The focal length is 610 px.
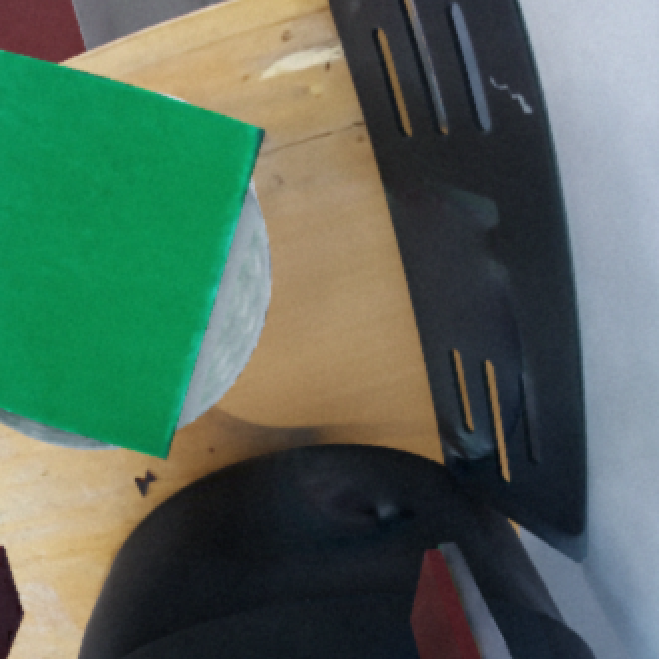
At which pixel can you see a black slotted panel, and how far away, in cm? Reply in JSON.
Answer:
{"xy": [514, 279], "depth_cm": 21.1}

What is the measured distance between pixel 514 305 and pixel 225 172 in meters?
0.119

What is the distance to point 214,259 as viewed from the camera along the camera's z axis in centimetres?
15.9

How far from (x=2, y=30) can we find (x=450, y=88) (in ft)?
2.201

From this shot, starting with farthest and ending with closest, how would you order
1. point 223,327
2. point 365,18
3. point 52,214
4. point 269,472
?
point 269,472 → point 365,18 → point 223,327 → point 52,214

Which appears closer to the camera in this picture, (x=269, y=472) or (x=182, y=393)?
(x=182, y=393)

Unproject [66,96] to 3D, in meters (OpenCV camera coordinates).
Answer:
(-0.065, -0.060, 0.138)

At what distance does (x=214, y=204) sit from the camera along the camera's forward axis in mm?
153

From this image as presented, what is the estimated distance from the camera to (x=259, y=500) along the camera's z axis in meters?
0.258

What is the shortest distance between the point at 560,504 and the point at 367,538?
0.081m

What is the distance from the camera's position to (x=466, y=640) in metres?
0.094

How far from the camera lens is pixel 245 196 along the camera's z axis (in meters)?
0.158

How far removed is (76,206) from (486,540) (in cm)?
22.9

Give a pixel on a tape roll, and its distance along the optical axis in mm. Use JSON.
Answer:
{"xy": [241, 287], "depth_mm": 166}

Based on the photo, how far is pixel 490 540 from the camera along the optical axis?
0.278 m

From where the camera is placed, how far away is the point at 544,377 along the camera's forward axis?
218 mm

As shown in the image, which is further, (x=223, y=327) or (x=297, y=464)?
(x=297, y=464)

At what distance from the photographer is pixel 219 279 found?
161 mm

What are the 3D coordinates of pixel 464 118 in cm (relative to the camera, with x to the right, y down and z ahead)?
(4.7, -7.1, 19.7)
